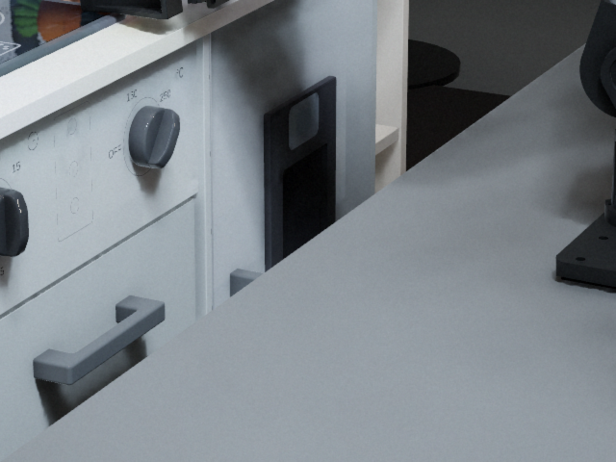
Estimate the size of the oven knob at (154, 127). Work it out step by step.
Actual size ~ 4.0 cm
Opposite edges: (146, 167), (159, 106)
Apparent size = sqrt((159 - 146)**2 + (167 - 106)**2) = 62 px
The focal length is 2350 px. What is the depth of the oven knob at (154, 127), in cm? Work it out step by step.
Depth = focal length * actual size / apparent size = 2350 * 4.0 / 62 = 151.6 cm
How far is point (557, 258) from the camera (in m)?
1.409
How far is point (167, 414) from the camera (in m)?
1.241
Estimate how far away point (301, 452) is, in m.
1.196
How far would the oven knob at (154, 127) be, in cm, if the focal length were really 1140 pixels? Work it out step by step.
Depth = focal length * actual size / apparent size = 1140 * 4.0 / 62 = 73.5 cm
